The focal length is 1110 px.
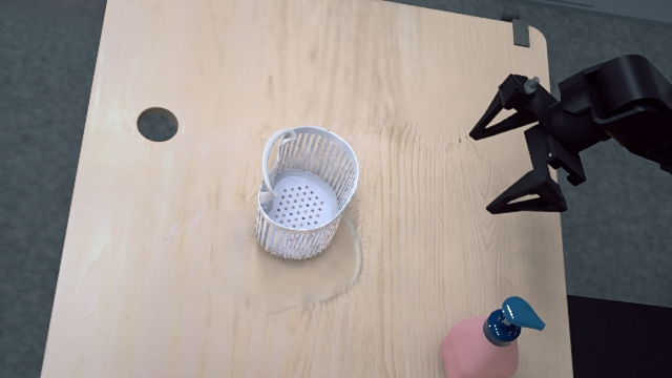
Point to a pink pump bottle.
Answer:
(490, 347)

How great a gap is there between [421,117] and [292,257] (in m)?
0.279

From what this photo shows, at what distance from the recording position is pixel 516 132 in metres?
1.455

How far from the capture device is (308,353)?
124.0cm

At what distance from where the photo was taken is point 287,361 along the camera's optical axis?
1.230m

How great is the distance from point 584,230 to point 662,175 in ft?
0.777

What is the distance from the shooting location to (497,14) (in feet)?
7.800

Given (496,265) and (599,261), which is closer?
(496,265)

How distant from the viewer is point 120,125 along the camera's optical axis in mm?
1335

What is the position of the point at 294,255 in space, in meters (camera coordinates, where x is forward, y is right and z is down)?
(1.292, -0.048, 0.078)

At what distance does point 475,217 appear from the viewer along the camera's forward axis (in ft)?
4.514

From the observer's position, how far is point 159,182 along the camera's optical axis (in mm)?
1308

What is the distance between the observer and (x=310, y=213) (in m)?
1.326

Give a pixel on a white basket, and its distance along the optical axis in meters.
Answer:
(269,188), 1.193 meters

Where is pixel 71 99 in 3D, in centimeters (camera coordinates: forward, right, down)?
(205.2, -49.0, -16.7)

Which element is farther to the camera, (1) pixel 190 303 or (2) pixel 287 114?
(2) pixel 287 114

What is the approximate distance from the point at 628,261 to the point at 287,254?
1.059 metres

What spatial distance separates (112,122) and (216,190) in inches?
6.01

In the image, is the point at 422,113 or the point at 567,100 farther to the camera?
the point at 422,113
